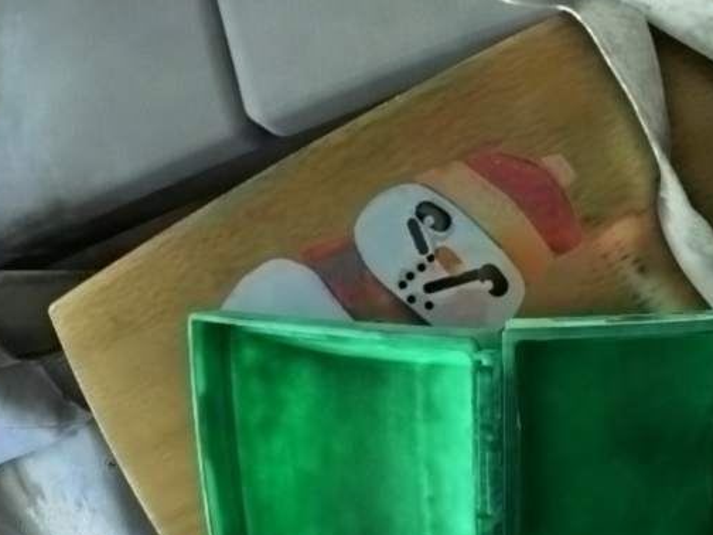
Q: Out of the spot at pixel column 410, row 456 and the spot at pixel column 471, row 215, which one is the farther away? Tell me briefly.
A: I'd go with the spot at pixel column 471, row 215.
Q: Between the spot at pixel column 664, row 251 and the spot at pixel column 102, row 282, what's closest to the camera? Tell me briefly.
A: The closer one is the spot at pixel column 664, row 251.
Q: What is the Euclidean distance between the spot at pixel column 296, row 426 and the spot at pixel column 330, row 449 (cm)? Tell me briefly.
A: Somewhere around 1.1 cm.
